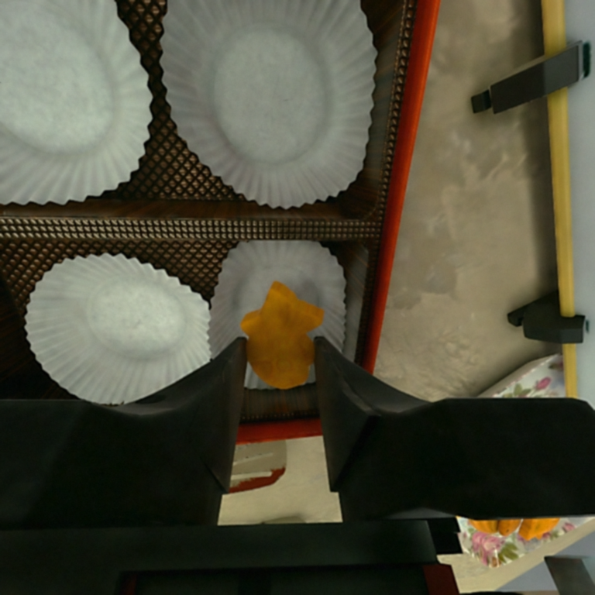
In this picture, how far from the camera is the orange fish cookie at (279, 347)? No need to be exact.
0.13 metres.
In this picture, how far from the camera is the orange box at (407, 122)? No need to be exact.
0.10 metres.
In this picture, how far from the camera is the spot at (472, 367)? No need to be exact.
0.23 metres.
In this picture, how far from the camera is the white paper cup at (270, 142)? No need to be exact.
0.14 metres.
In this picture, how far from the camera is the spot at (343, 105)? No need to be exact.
0.13 metres.
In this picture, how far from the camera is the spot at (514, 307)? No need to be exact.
0.21 metres.
